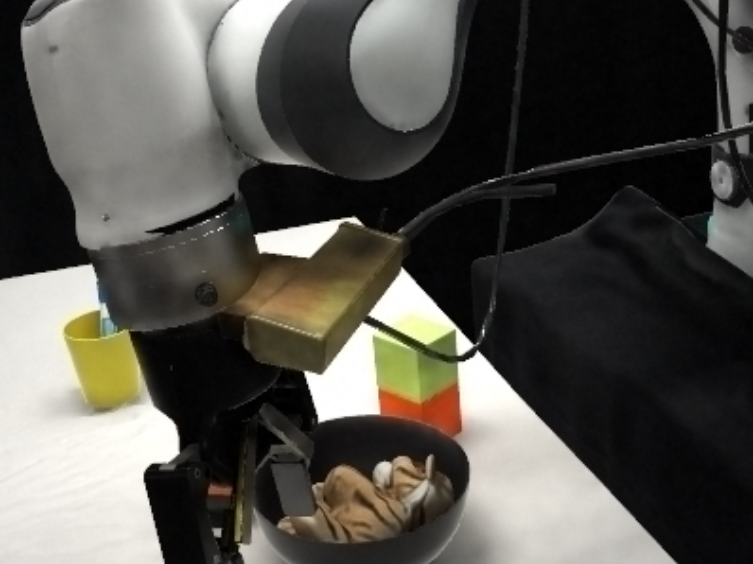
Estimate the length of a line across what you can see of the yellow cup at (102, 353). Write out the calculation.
True size ≈ 10.5 cm
Endpoints: (89, 312), (119, 404)
Size in the image = √((119 − 89)² + (404 − 312)²) = 97 px
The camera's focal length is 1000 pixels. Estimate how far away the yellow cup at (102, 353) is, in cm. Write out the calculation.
Distance from the camera = focal length × true size / size in the image = 1000 × 10.5 / 97 = 108.2 cm
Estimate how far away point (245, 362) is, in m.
0.524
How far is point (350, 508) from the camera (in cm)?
72.9
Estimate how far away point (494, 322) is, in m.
1.145
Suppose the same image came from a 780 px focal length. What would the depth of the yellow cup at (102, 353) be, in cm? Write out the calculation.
Distance from the camera = focal length × true size / size in the image = 780 × 10.5 / 97 = 84.4 cm
